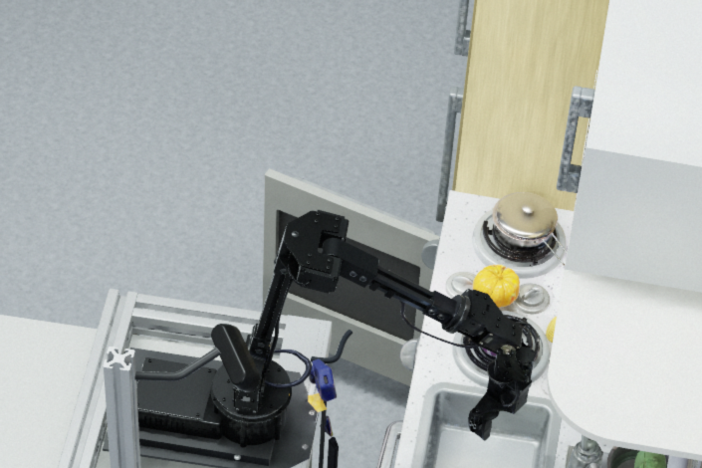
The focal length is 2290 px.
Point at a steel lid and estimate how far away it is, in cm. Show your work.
Pixel: (532, 209)
Endpoints: (495, 216), (557, 216)
Size in pixels = 557 - 495 = 62 px
True size ≈ 8.8 cm
Depth = focal length * true size / size in pixels = 2290 * 8.8 / 62 = 325.0 cm
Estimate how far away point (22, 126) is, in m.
4.068
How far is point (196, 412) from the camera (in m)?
2.958
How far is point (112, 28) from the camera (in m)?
4.239
